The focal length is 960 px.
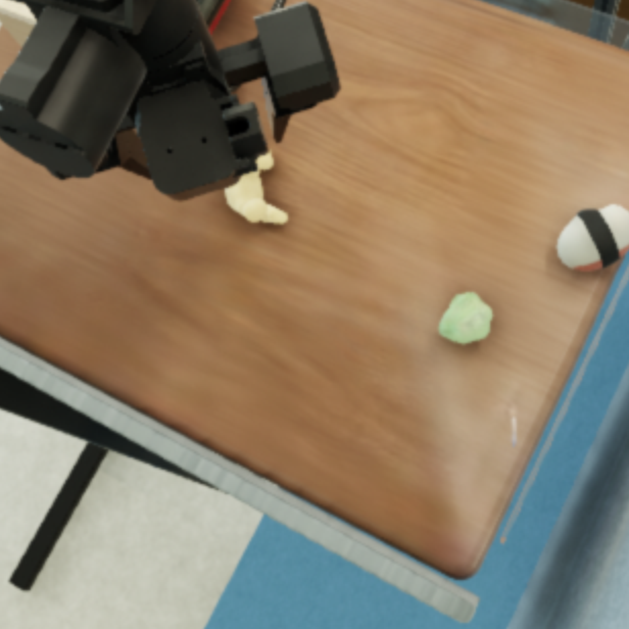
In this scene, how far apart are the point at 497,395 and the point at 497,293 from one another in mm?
73

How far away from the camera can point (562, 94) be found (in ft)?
2.342

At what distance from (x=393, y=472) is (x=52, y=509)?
84.1 centimetres

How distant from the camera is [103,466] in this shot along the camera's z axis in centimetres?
138.9

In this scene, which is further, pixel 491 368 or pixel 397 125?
pixel 397 125

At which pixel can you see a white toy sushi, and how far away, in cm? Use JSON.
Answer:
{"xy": [585, 237], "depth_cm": 64.4}

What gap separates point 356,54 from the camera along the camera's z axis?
2.469 ft

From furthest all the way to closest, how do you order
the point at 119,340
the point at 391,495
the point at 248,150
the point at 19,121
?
1. the point at 119,340
2. the point at 391,495
3. the point at 248,150
4. the point at 19,121

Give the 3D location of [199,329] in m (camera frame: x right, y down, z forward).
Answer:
(-0.086, 0.011, 0.712)

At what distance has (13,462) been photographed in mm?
1414

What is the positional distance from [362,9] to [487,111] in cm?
13.6

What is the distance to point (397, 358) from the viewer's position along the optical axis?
2.233 feet

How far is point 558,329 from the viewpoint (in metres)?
0.667

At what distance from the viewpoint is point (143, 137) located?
0.531 metres

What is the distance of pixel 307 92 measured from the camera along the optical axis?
1.863 ft

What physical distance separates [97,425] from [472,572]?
0.264 meters

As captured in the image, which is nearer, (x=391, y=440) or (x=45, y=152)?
(x=45, y=152)

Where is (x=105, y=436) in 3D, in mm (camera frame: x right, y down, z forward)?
(-134, 78, 616)
